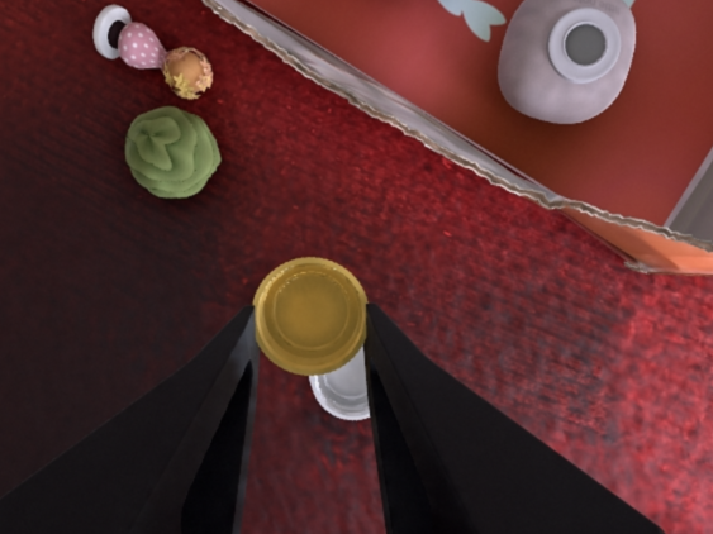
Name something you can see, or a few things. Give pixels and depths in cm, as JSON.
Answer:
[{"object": "yellow bottle cap", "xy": [308, 319], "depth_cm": 12.0}, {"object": "pink polka-dot ornament", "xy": [190, 81], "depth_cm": 16.8}, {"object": "green swirled ornament", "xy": [170, 160], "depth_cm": 15.3}]

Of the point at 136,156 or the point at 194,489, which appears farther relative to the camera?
the point at 136,156

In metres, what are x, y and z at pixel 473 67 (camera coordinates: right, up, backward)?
(0.052, 0.091, -0.193)

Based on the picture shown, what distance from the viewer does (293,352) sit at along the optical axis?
0.120 m

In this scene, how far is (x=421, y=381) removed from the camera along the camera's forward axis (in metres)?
0.071

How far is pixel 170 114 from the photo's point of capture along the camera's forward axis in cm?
15.8

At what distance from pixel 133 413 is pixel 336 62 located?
16.8 cm

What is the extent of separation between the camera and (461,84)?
0.192 m

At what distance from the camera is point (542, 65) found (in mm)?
168

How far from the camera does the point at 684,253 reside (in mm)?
163

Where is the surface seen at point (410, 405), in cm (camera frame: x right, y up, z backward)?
(0.8, -2.2, -6.5)

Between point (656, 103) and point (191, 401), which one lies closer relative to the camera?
point (191, 401)

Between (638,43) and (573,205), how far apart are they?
0.117 meters

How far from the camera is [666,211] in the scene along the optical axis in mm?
202

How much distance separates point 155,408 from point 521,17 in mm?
191

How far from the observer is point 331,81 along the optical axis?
0.145 meters

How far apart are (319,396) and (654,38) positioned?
220 millimetres
